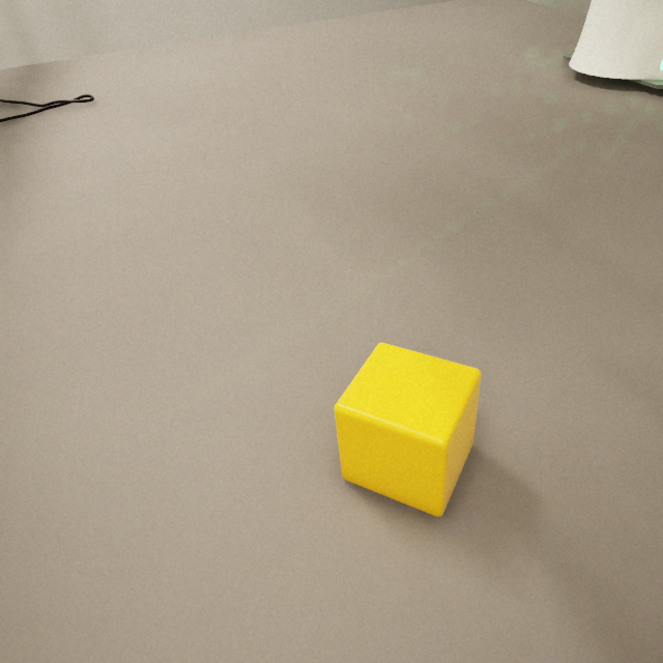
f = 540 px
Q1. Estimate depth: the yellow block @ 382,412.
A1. Approx. 22.2 cm

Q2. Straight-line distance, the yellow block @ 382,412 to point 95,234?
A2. Approx. 36.9 cm

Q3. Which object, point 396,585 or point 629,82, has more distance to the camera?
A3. Point 629,82

